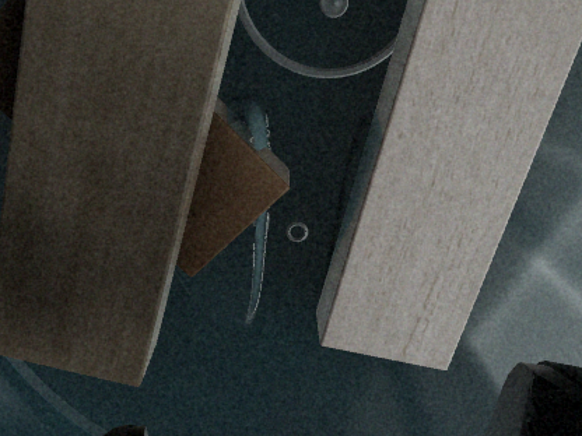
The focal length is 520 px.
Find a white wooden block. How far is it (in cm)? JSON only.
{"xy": [512, 25], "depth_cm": 9.2}
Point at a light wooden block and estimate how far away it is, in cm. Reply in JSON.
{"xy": [59, 287], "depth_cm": 9.3}
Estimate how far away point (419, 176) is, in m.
0.101
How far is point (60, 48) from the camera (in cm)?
7.9
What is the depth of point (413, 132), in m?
0.098
